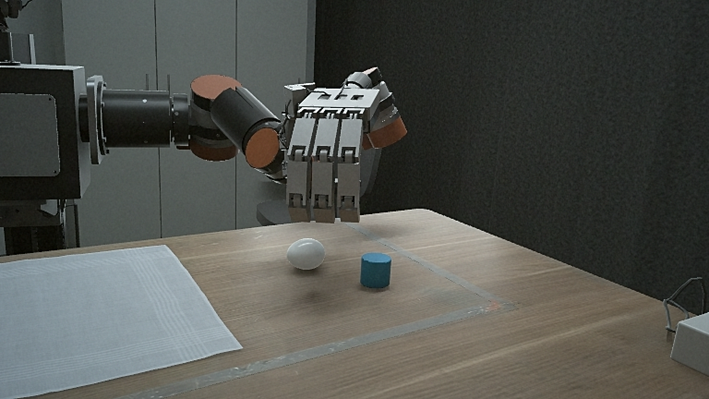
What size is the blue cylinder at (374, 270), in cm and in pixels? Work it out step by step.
Physical size ~ 4.1 cm
Endpoints: (361, 270), (390, 270)
Size in pixels = 390 - 361 = 29 px
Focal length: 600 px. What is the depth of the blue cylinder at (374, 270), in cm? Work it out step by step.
Distance from the camera = focal length * physical size / size in pixels = 600 * 4.1 / 29 = 84.8 cm
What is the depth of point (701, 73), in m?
1.900
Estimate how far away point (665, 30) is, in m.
1.978
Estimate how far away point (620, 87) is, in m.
2.134
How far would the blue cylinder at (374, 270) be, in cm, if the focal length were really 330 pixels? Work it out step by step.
Distance from the camera = focal length * physical size / size in pixels = 330 * 4.1 / 29 = 46.7 cm
